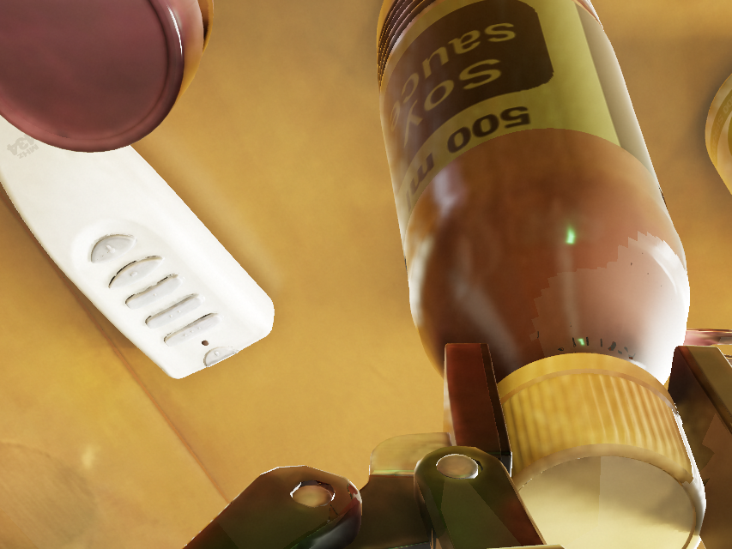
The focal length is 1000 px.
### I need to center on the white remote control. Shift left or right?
left

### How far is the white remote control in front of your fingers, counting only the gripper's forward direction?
approximately 18 centimeters

